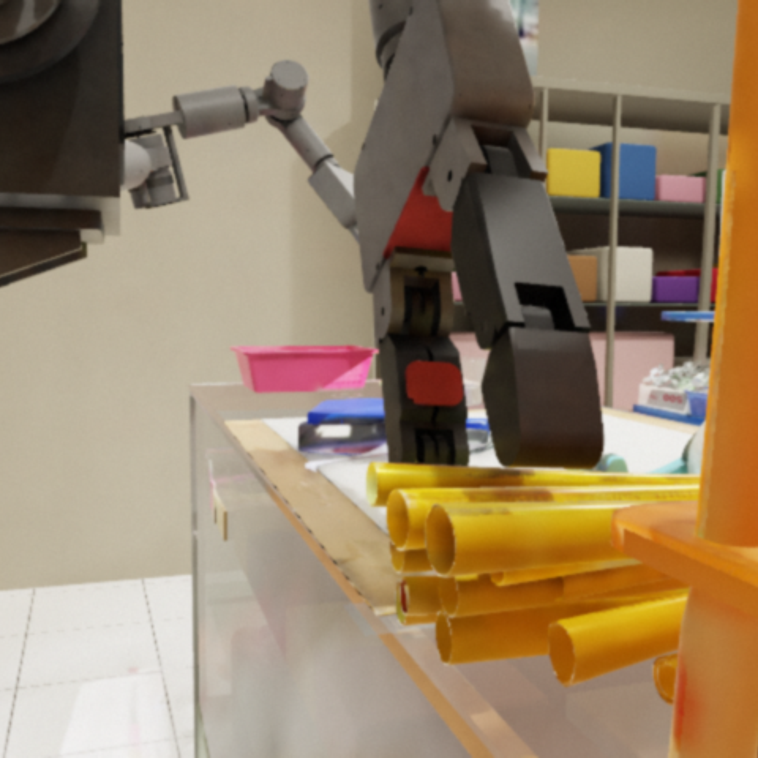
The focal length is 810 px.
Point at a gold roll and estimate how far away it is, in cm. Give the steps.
Position in the image: (567, 532)
Edges: (551, 502), (556, 564)
Apparent size = sqrt((556 - 551)^2 + (564 - 502)^2) = 62 px
True size ≈ 2.4 cm
Depth = focal length * true size / apparent size = 810 * 2.4 / 62 = 31.4 cm
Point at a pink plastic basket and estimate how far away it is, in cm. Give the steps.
Position in the image: (338, 365)
Edges: (240, 369), (367, 369)
Apparent size = 367 - 240 = 127 px
True size ≈ 24.5 cm
Depth = focal length * true size / apparent size = 810 * 24.5 / 127 = 156.3 cm
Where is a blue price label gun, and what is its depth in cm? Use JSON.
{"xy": [359, 422], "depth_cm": 81.6}
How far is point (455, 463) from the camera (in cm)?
46.7
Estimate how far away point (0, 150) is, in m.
0.536
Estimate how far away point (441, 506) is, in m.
0.310
